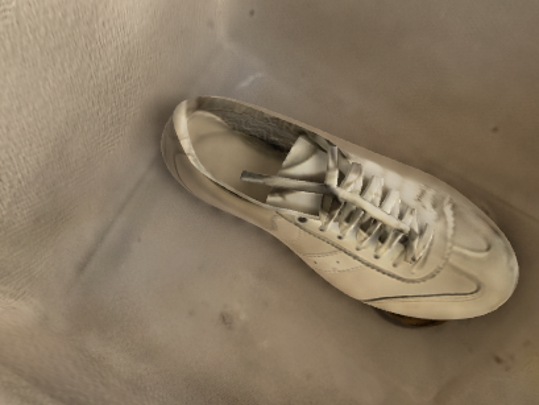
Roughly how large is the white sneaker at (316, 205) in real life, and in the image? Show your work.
Real size: about 24.0 cm
Edges: (160, 143), (516, 286)
Size in the image = sqrt((516 - 160)^2 + (286 - 143)^2) = 384 px
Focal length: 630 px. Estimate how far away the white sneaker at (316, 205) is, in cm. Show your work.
Distance = focal length * real size / size in the image = 630 * 24.0 / 384 = 39.4 cm
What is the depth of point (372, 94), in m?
0.44
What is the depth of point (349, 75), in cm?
43.4
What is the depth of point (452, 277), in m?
0.39
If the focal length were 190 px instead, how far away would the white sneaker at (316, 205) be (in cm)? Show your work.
Distance = focal length * real size / size in the image = 190 * 24.0 / 384 = 11.9 cm
